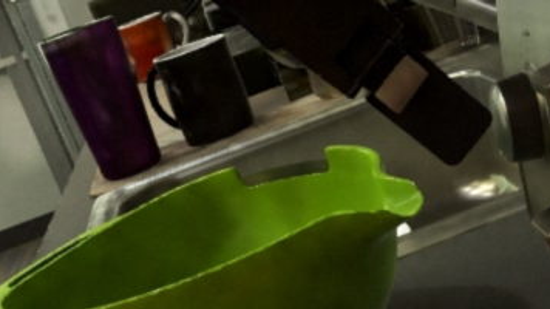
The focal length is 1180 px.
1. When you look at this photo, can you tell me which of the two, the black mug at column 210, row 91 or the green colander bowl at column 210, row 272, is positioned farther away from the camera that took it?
black mug
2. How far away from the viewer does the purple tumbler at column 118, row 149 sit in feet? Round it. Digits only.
4
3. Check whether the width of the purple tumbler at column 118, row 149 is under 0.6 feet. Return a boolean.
True
